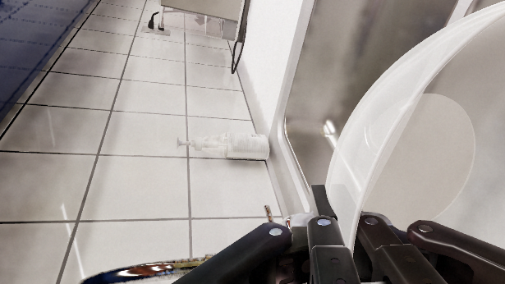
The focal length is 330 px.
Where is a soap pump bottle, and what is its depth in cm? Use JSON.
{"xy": [240, 151], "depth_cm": 81.0}
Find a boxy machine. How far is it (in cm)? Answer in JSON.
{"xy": [186, 6], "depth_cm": 112.0}
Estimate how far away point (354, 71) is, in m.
0.70
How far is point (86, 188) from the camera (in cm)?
67.7
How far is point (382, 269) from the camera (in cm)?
9.9
